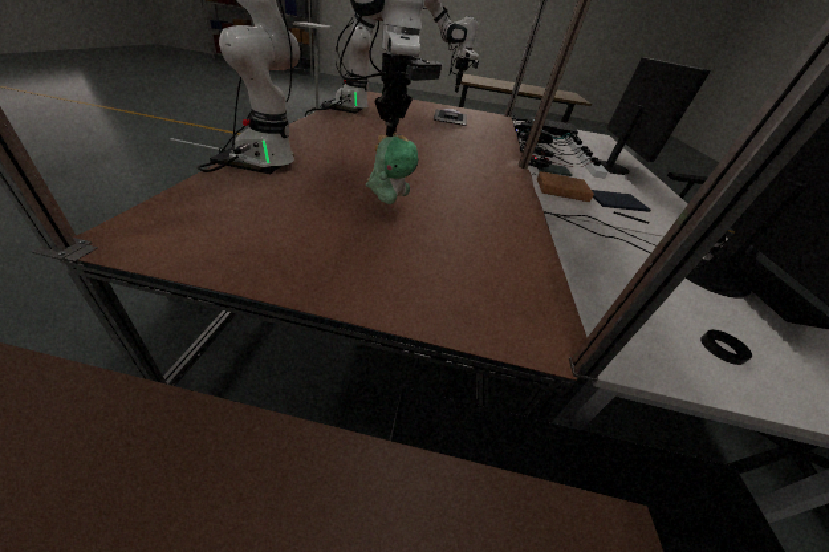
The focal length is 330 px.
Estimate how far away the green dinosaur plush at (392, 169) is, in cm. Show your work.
Real size ≈ 18.7 cm
Edges: (384, 202), (401, 135)
Size in the image = √((401 - 384)² + (202 - 135)²) = 69 px
Distance = focal length × real size / size in the image = 330 × 18.7 / 69 = 89.4 cm
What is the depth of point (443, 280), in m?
0.820
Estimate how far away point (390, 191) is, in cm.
95.0
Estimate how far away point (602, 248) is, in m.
1.062
